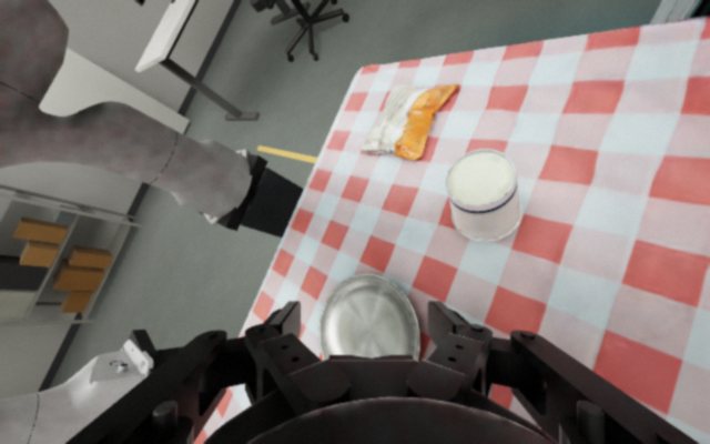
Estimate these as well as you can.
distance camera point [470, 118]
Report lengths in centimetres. 30.8 centimetres
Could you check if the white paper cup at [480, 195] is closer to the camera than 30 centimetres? Yes
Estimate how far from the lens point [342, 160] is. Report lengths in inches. 16.1 inches
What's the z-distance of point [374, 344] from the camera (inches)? 11.2 inches
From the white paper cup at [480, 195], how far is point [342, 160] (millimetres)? 263 millimetres
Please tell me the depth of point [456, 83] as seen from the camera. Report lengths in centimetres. 33.4 centimetres
